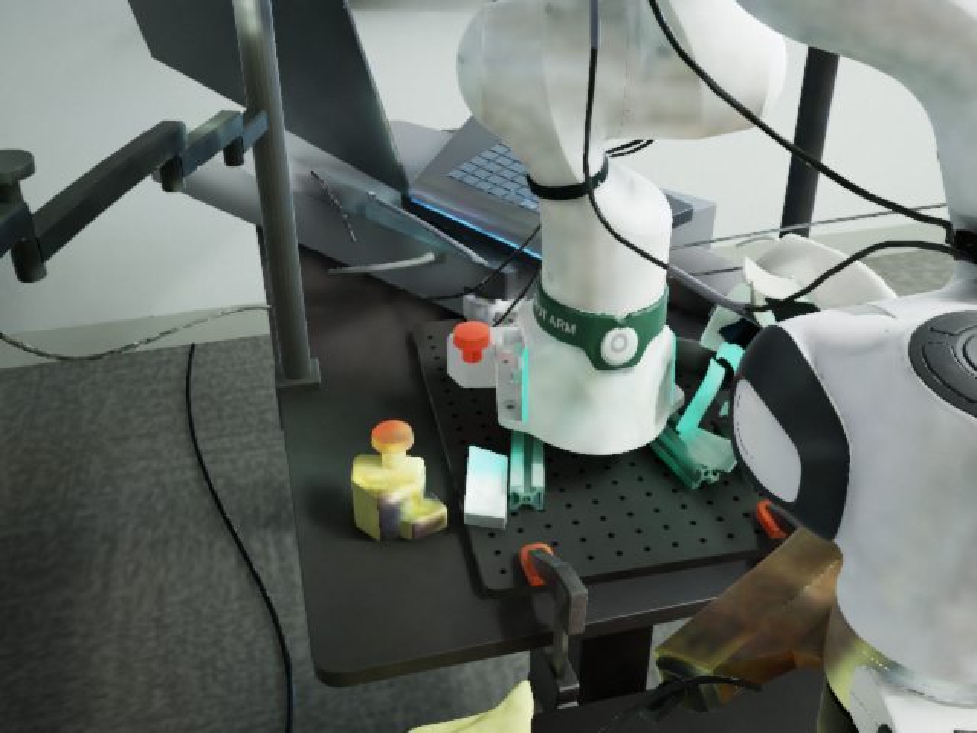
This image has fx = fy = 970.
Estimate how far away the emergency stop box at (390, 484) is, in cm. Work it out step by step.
True span ≈ 7.1 cm
Edge pixels: (352, 502), (424, 470)
Apparent span = √((424 − 352)² + (502 − 470)²) = 79 px
Depth = focal length × true span ÷ apparent span = 970 × 7.1 ÷ 79 = 87.2 cm
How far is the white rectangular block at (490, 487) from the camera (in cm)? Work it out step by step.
True span ≈ 3.8 cm
Edge pixels: (465, 486), (506, 489)
Apparent span = √((506 − 465)² + (489 − 486)²) = 41 px
Depth = focal length × true span ÷ apparent span = 970 × 3.8 ÷ 41 = 89.9 cm
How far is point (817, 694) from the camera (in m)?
0.813
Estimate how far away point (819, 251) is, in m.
0.873
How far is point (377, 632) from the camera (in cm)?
79.6
